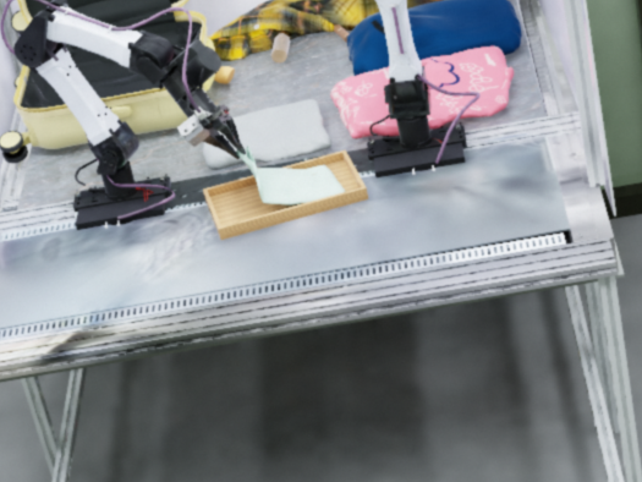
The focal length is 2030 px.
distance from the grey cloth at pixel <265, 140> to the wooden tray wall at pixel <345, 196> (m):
0.4
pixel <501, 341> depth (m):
4.8
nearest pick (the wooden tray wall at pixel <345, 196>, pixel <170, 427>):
wooden tray wall at pixel <345, 196>
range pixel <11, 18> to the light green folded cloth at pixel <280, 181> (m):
1.0
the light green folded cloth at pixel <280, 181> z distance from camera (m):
4.0
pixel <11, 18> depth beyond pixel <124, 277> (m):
0.9
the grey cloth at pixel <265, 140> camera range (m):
4.2
